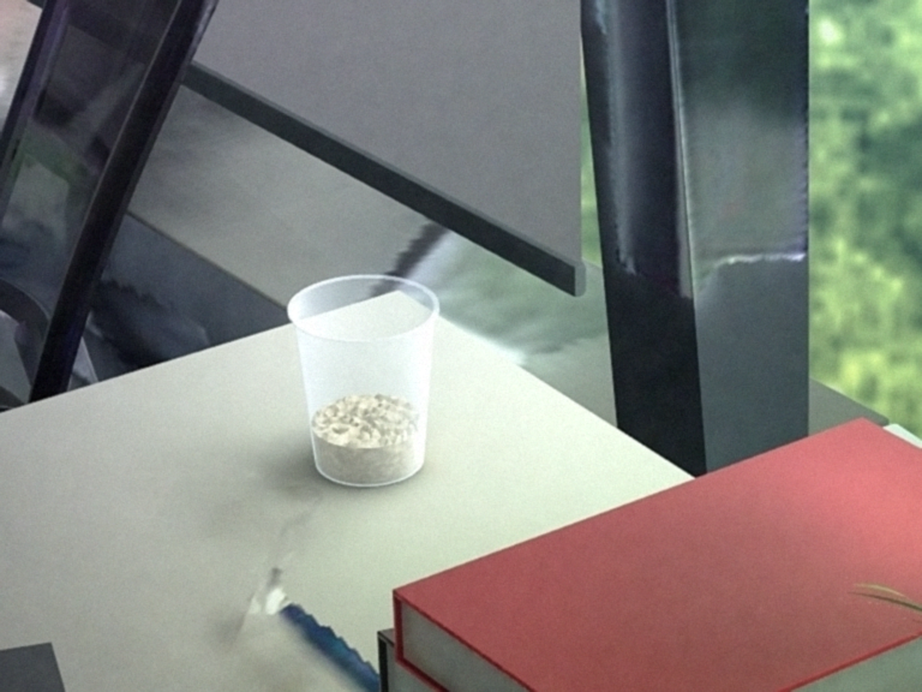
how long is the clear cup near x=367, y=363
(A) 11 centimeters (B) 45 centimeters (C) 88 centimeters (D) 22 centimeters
A
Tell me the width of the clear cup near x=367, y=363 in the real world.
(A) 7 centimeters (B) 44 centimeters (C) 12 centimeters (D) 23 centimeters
A
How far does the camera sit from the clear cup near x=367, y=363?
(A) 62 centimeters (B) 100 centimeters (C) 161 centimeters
C
